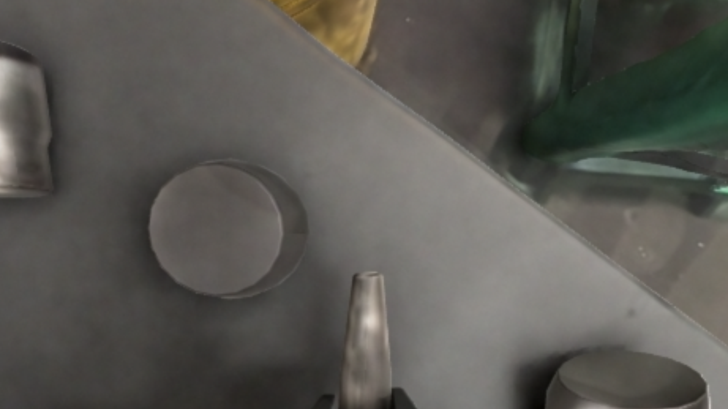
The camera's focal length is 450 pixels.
Give me the width of the round metal disc at (225, 229), please. Measure in inches. Leave out the unit.

1.7

Depth reading at the round metal disc at (225, 229)? Measure in inches. Leave out the unit.

4.8

